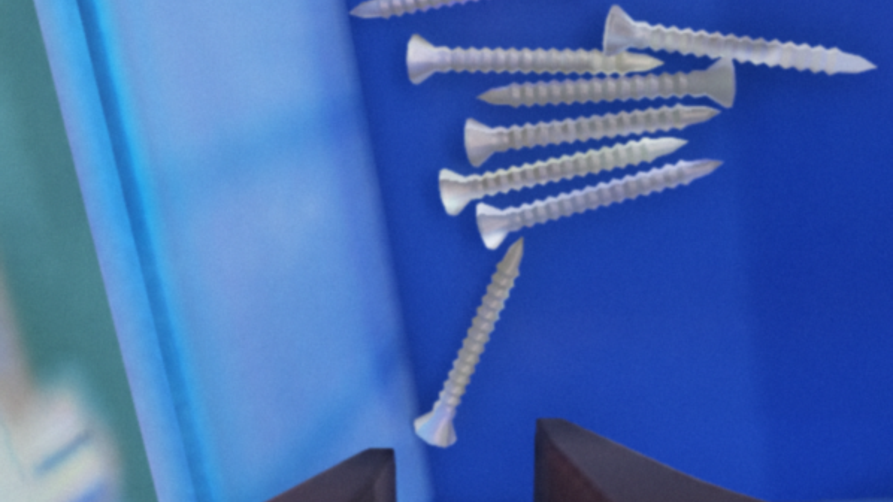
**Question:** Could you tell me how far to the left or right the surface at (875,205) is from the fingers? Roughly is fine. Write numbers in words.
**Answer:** Five centimetres right.

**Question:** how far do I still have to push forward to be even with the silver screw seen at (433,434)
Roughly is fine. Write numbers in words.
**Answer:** Three centimetres.

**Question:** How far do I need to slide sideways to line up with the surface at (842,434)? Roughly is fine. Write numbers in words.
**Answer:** Five centimetres right.

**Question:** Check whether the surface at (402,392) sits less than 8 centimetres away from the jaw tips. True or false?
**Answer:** True.

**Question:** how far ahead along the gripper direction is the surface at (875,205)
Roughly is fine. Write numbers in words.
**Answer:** Two centimetres.

